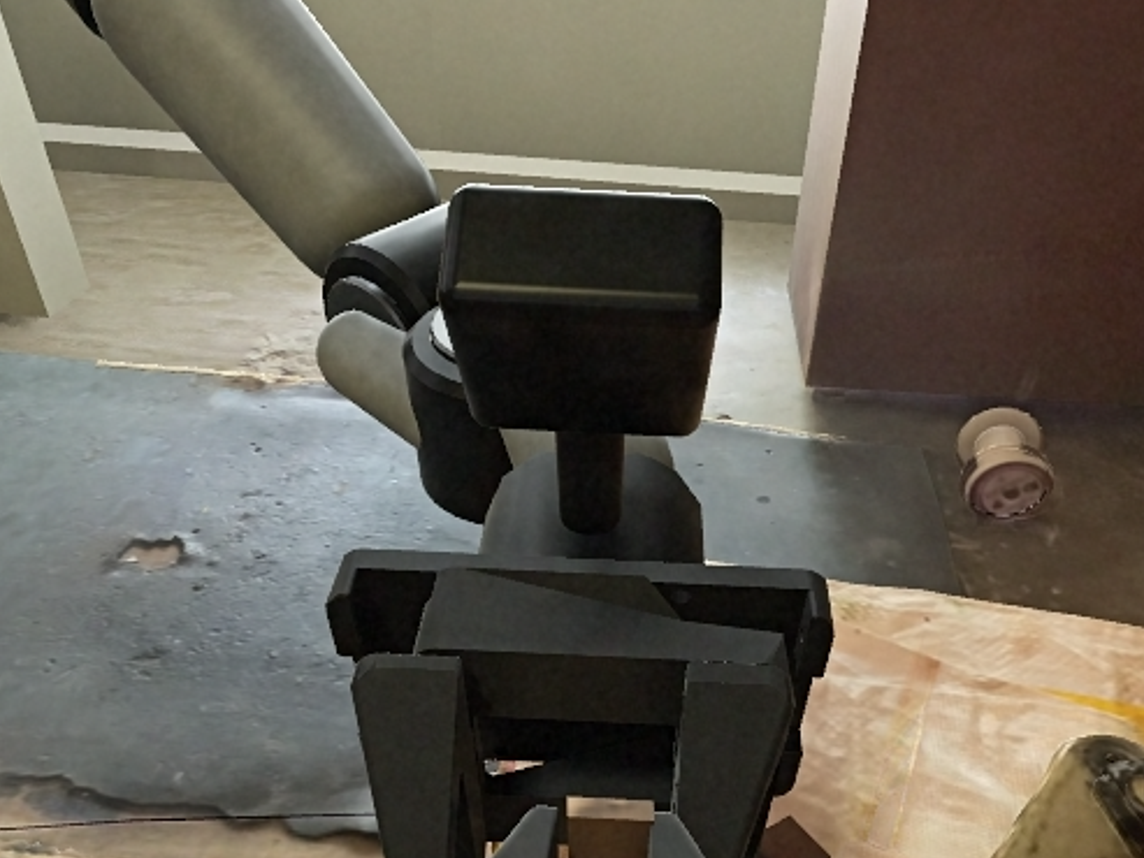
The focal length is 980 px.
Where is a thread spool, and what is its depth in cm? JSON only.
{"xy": [1012, 488], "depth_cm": 98.5}
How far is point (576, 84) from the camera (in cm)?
165.6
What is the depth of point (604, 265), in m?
0.142
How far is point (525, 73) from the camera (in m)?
1.653
